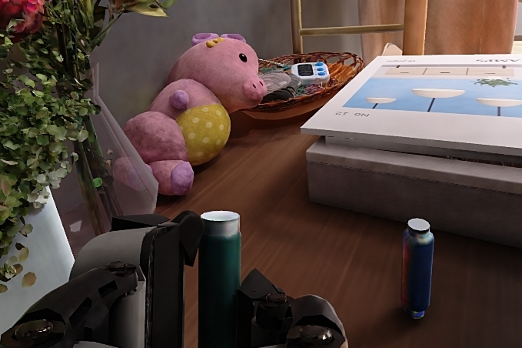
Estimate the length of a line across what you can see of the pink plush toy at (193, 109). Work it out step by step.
True size ≈ 8.8 cm
Edges: (165, 87), (228, 137)
Apparent size = √((228 - 165)² + (137 - 87)²) = 80 px
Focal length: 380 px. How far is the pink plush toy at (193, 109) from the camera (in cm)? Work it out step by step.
Depth = focal length · true size / apparent size = 380 · 8.8 / 80 = 41.8 cm
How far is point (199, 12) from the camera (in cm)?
53.8
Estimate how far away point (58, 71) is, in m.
0.243
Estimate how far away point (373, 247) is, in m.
0.276
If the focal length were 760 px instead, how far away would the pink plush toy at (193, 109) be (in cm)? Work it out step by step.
Depth = focal length · true size / apparent size = 760 · 8.8 / 80 = 83.6 cm
